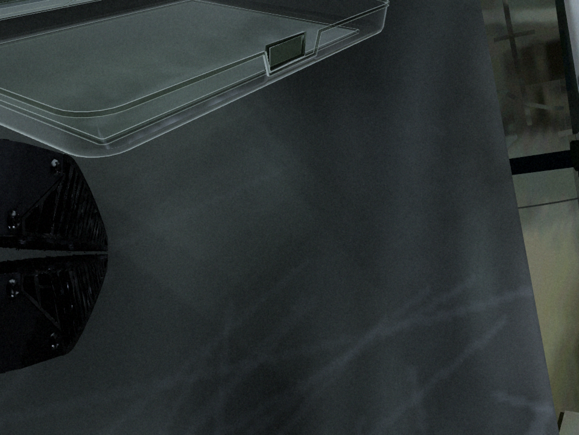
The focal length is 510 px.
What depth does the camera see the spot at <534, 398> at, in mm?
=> 843 mm
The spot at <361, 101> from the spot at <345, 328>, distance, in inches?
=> 8.3 in
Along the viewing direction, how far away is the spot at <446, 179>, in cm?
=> 62.8 cm
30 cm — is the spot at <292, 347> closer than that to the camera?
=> No
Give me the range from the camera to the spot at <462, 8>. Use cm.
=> 70.6 cm
